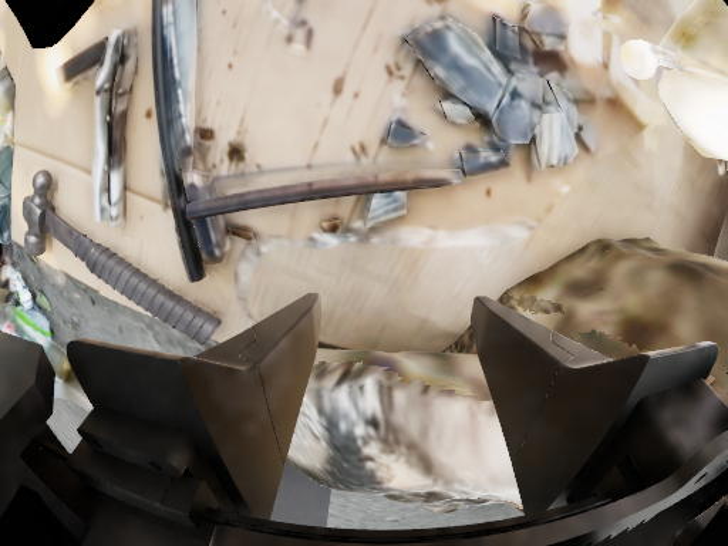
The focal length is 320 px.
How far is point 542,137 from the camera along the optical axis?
21.9 centimetres

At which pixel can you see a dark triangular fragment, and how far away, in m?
(403,137), 0.236 m

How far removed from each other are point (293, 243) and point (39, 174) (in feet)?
1.083

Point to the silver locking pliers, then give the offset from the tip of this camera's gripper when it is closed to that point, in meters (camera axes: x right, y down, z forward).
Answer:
(120, 53), offset (-0.228, -0.208, 0.071)

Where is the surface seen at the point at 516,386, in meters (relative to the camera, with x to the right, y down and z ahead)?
(0.040, 0.030, 0.076)

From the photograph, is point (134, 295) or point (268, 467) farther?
point (134, 295)

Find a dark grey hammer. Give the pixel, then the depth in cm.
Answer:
[167,312], 28.7 cm

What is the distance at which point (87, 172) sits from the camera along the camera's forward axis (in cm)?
25.8

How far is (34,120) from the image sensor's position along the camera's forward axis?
222 mm

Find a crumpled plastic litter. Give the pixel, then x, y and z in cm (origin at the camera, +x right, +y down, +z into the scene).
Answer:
(36, 323), at (-63.5, 9.8, 39.3)

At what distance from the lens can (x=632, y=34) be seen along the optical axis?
6.47 inches

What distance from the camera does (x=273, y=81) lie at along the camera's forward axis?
0.220 m

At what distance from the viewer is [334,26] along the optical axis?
19.6 cm

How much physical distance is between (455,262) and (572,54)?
0.221 m

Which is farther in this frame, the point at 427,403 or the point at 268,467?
the point at 427,403

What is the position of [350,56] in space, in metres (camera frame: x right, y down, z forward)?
(-0.010, -0.165, 0.208)

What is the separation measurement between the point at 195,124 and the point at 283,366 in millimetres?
249

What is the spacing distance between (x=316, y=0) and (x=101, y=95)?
0.692 ft

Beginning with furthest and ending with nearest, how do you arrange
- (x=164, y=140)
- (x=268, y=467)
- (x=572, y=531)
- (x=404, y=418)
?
1. (x=164, y=140)
2. (x=404, y=418)
3. (x=268, y=467)
4. (x=572, y=531)

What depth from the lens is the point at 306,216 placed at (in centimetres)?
27.9

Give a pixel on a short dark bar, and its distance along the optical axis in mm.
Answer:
(91,60), 188 mm

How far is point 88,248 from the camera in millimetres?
268
